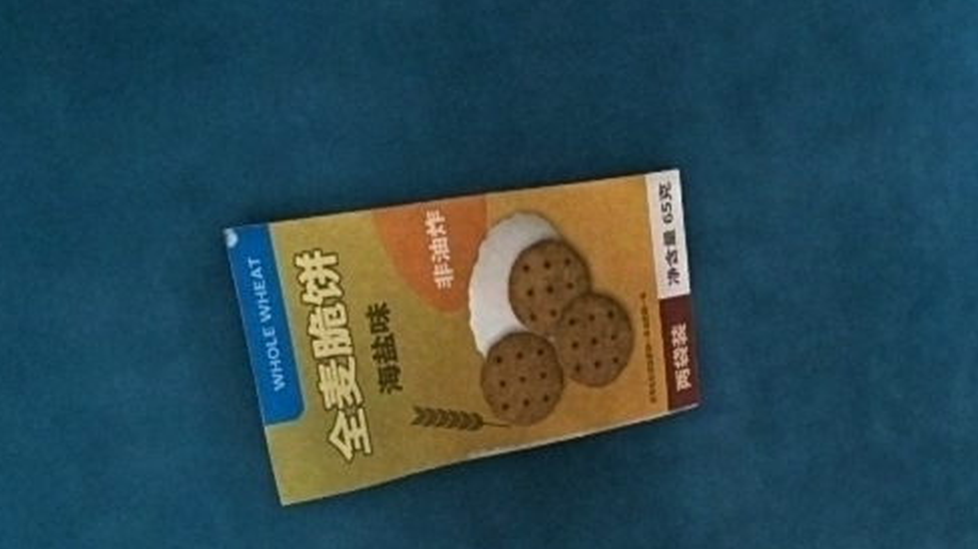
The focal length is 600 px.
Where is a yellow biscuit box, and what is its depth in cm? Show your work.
Location: (550, 355)
Opposite edges: (252, 367), (691, 307)
Span in the image = sqrt((691 - 252)^2 + (367 - 307)^2) = 443 px
Physical span ≈ 15.0 cm
Distance = focal length * physical span / span in the image = 600 * 15.0 / 443 = 20.3 cm
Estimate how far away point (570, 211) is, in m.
0.20
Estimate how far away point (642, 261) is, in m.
0.21
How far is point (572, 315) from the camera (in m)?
0.21
